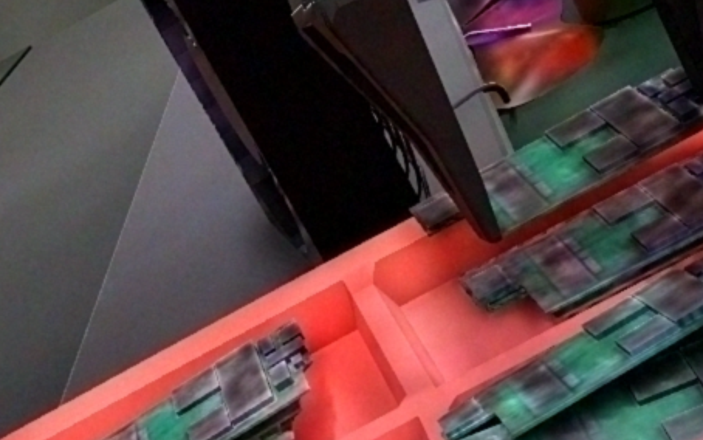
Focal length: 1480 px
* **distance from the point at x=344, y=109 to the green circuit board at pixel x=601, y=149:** 93mm.
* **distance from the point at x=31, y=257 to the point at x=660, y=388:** 588mm.
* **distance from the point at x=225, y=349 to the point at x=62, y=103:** 928mm.
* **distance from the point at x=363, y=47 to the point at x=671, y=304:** 93mm.
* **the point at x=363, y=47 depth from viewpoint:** 347mm.
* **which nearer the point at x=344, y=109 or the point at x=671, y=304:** The point at x=671, y=304.
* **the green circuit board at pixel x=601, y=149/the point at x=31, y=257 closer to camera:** The green circuit board at pixel x=601, y=149.
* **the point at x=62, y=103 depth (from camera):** 1318mm.
